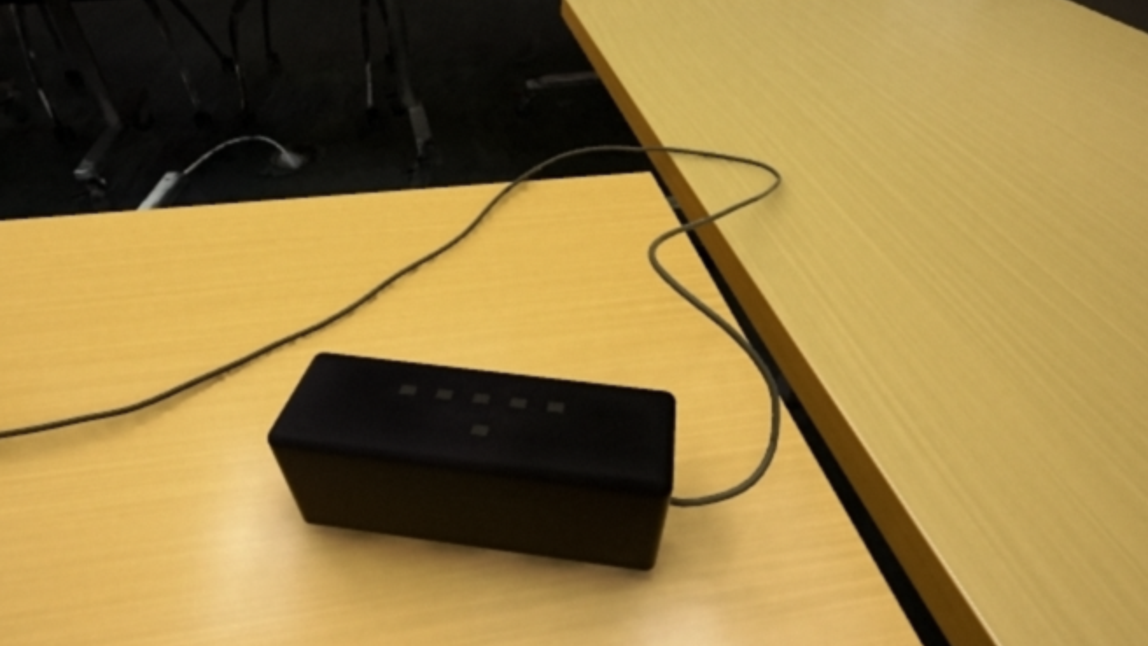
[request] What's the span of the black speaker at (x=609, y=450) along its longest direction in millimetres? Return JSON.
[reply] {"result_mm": 183}
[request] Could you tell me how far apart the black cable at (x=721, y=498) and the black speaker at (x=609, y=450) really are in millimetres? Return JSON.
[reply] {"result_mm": 60}
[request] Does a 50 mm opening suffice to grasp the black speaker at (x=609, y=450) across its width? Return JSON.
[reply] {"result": false}
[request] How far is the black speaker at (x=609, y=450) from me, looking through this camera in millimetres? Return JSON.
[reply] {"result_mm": 293}
